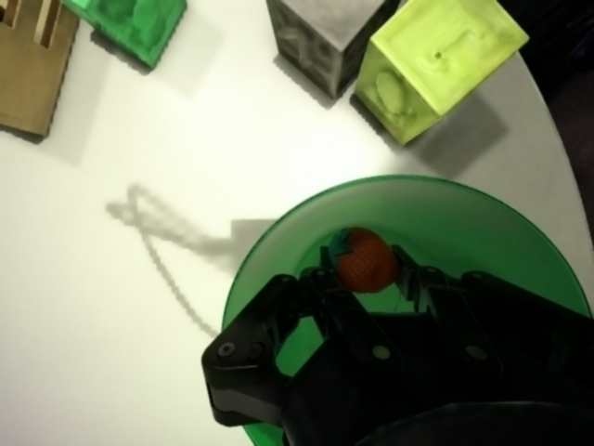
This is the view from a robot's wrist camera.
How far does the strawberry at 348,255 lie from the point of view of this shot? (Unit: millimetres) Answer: 135
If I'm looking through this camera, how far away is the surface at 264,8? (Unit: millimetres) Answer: 168
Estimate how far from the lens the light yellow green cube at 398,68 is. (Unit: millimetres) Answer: 114
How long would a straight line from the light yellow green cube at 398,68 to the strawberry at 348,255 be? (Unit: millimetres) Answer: 100
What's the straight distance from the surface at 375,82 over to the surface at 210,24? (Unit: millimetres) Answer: 133
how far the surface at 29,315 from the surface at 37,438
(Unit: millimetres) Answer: 119
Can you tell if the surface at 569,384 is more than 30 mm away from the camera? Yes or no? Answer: Yes
